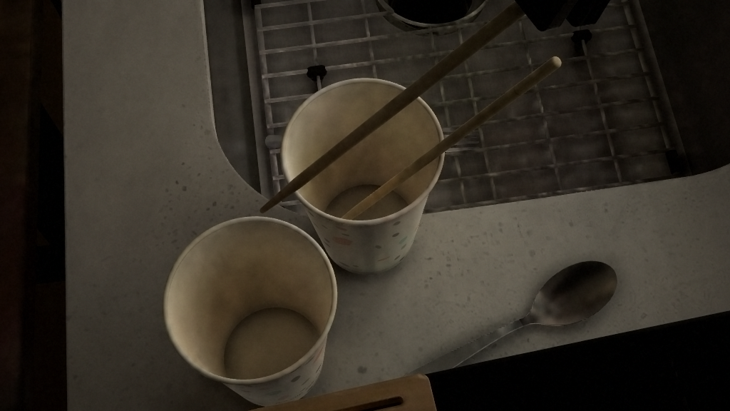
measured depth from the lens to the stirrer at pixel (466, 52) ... 12.0 inches.
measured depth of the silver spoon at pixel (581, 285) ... 23.7 inches.
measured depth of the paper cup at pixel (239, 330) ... 23.5 inches.
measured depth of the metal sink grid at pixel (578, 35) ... 36.9 inches.
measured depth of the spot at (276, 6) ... 39.1 inches.
